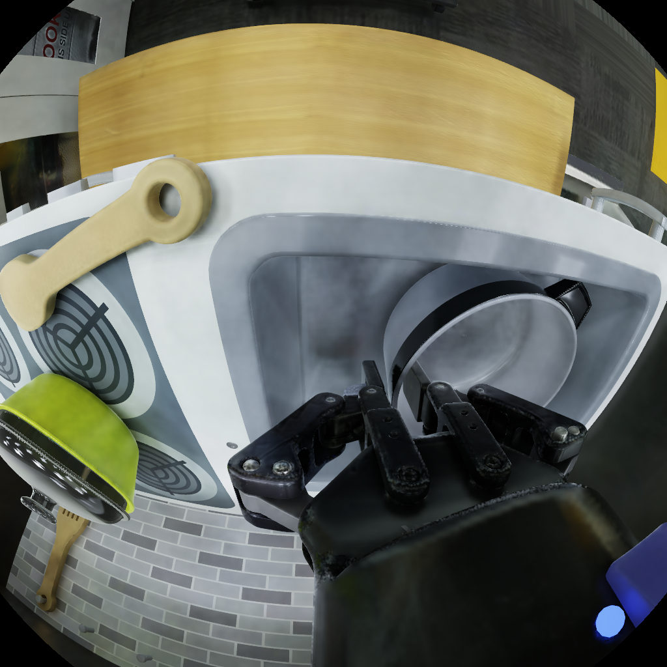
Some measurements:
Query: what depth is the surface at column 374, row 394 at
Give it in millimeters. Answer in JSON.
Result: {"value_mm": 121}
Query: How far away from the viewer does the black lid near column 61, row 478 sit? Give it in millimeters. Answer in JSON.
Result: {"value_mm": 87}
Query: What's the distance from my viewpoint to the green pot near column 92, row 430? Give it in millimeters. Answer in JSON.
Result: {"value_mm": 118}
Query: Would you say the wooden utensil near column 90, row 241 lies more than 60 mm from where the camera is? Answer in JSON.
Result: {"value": true}
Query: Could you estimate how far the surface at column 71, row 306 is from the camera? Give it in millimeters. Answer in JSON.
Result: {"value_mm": 102}
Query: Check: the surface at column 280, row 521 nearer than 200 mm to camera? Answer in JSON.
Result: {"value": true}
